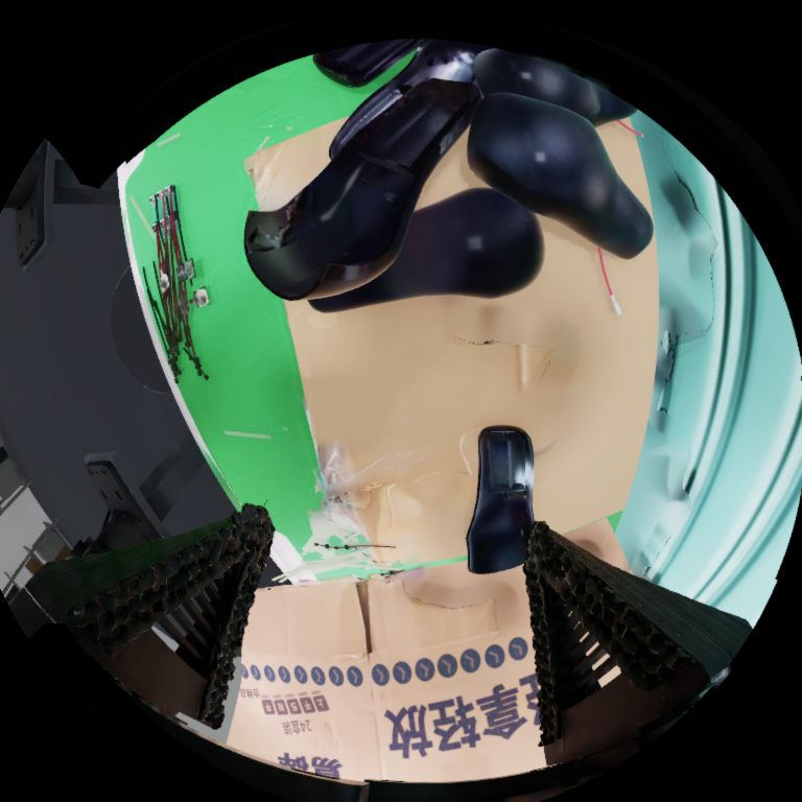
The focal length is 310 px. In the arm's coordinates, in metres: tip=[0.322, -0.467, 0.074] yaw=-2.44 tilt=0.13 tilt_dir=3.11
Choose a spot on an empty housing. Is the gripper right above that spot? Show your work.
Empty housing: at (338, 225)
Where the gripper would land: (392, 387)
Error right in the image ≈ -0.030 m
Error up in the image ≈ 0.105 m
Image right, in the arm's axes = (cos(yaw), sin(yaw)) = (cos(-2.44), sin(-2.44)) = (-0.764, -0.645)
Image up, in the arm's axes = (-sin(yaw), cos(yaw)) = (0.645, -0.764)
Move = error right × image right + error up × image up = -0.030 × (-0.764, -0.645) + 0.105 × (0.645, -0.764) = (0.091, -0.061) m
Goal = tip + move = (0.322, -0.467) + (0.091, -0.061) = (0.413, -0.528) m
Distance to move = √(0.091² + (-0.061)²) = 0.110 m
Lined up (within 0.02 m)? 0.110 ≥ 0.02, so no
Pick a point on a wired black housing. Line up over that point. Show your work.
Wired black housing: at (531, 152)
Where the gripper would land: (392, 387)
Error right in the image ≈ 0.055 m
Error up in the image ≈ 0.138 m
Image right, in the arm's axes = (cos(yaw), sin(yaw)) = (cos(-2.44), sin(-2.44)) = (-0.764, -0.645)
Image up, in the arm's axes = (-sin(yaw), cos(yaw)) = (0.645, -0.764)
Move = error right × image right + error up × image up = 0.055 × (-0.764, -0.645) + 0.138 × (0.645, -0.764) = (0.047, -0.141) m
Goal = tip + move = (0.322, -0.467) + (0.047, -0.141) = (0.369, -0.608) m
Distance to move = √(0.047² + (-0.141)²) = 0.149 m
Lined up before moving (within 0.02 m)? 0.149 ≥ 0.02, so no
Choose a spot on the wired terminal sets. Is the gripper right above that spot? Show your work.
Wired terminal sets: at (165, 216)
Where the gripper would land: (392, 387)
Error right in the image ≈ -0.161 m
Error up in the image ≈ 0.135 m
Image right, in the arm's axes = (cos(yaw), sin(yaw)) = (cos(-2.44), sin(-2.44)) = (-0.764, -0.645)
Image up, in the arm's axes = (-sin(yaw), cos(yaw)) = (0.645, -0.764)
Move = error right × image right + error up × image up = -0.161 × (-0.764, -0.645) + 0.135 × (0.645, -0.764) = (0.210, 0.001) m
Goal = tip + move = (0.322, -0.467) + (0.210, 0.001) = (0.532, -0.466) m
Distance to move = √(0.210² + 0.001²) = 0.210 m
Lined up (within 0.02 m)? 0.210 ≥ 0.02, so no
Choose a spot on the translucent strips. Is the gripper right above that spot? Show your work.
Translucent strips: at (325, 564)
Where the gripper would land: (392, 387)
Error right in the image ≈ -0.072 m
Error up in the image ≈ -0.205 m
Image right, in the arm's axes = (cos(yaw), sin(yaw)) = (cos(-2.44), sin(-2.44)) = (-0.764, -0.645)
Image up, in the arm's axes = (-sin(yaw), cos(yaw)) = (0.645, -0.764)
Move = error right × image right + error up × image up = -0.072 × (-0.764, -0.645) + (-0.205) × (0.645, -0.764) = (-0.077, 0.203) m
Goal = tip + move = (0.322, -0.467) + (-0.077, 0.203) = (0.245, -0.264) m
Distance to move = √((-0.077)² + 0.203²) = 0.217 m
Lined up (within 0.02 m)? 0.217 ≥ 0.02, so no
